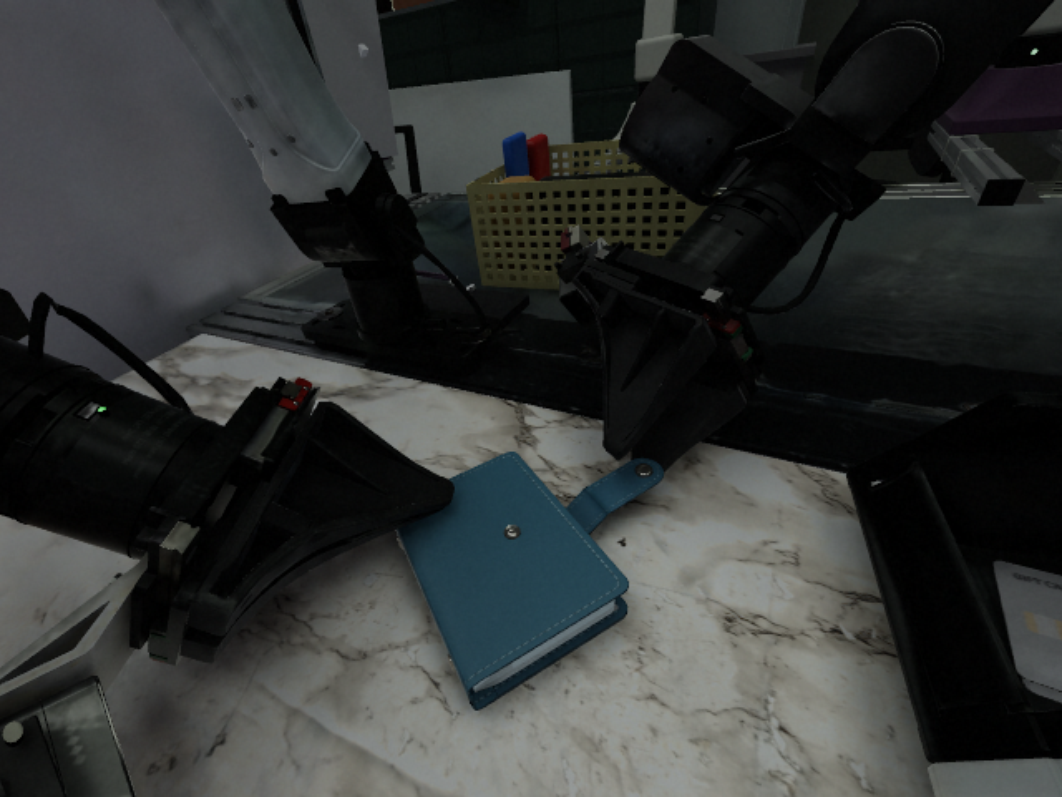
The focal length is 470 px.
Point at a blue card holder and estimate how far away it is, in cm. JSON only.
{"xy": [520, 565], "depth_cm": 21.4}
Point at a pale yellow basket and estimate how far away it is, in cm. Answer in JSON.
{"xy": [531, 281], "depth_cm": 51.0}
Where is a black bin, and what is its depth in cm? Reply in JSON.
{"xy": [984, 479], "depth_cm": 19.5}
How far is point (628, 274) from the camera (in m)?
0.267
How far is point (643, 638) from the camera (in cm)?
20.3
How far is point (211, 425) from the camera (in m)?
0.190
